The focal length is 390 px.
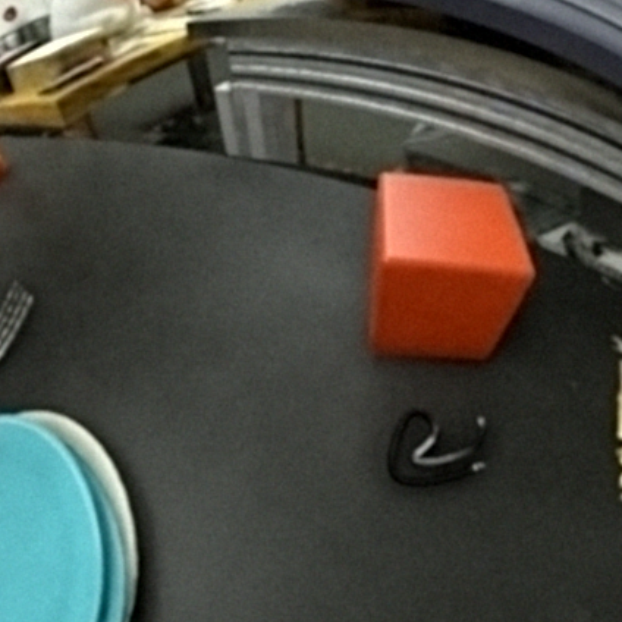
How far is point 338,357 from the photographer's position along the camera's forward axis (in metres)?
0.138

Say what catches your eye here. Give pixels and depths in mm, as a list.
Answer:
- small box (34,71): 344 mm
- red block (464,238): 103 mm
- small black clip (417,412): 119 mm
- blue plate (16,584): 77 mm

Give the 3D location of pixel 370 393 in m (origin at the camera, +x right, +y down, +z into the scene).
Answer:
(0.020, 0.028, 0.128)

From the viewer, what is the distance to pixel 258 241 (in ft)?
0.583

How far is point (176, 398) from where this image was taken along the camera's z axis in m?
0.132

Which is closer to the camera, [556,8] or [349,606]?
[349,606]

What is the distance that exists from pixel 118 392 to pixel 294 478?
75mm

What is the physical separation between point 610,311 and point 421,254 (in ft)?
0.385

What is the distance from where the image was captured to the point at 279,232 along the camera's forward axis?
0.181 m

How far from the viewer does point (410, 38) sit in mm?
148

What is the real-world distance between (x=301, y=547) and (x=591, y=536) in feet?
0.315

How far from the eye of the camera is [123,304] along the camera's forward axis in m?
0.161

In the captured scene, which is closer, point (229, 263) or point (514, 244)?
point (514, 244)

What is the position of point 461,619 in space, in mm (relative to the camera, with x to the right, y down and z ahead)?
(41, 88, 80)

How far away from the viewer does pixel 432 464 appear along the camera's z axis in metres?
0.105

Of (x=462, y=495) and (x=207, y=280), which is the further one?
(x=207, y=280)

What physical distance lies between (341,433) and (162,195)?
169 mm

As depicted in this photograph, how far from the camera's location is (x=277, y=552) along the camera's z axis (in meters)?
0.098
